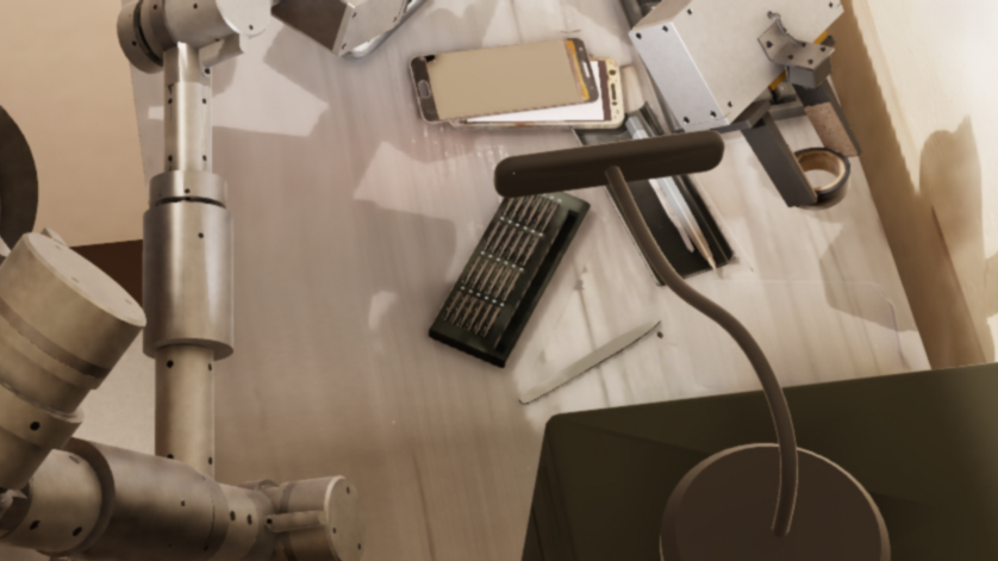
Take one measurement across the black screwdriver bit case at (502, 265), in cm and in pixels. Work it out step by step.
Physical span ≈ 6.2 cm
Edge pixels: (474, 250), (546, 290)
Span in the image = √((546 − 474)² + (290 − 250)²) = 82 px
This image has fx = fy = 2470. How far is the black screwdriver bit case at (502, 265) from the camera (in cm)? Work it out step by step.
Depth = focal length × physical span ÷ span in the image = 2470 × 6.2 ÷ 82 = 186.8 cm
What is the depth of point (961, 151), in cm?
192.5
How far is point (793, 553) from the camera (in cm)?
132.4
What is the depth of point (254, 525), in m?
1.501
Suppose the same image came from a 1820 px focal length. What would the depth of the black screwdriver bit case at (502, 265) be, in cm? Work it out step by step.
Depth = focal length × physical span ÷ span in the image = 1820 × 6.2 ÷ 82 = 137.6 cm
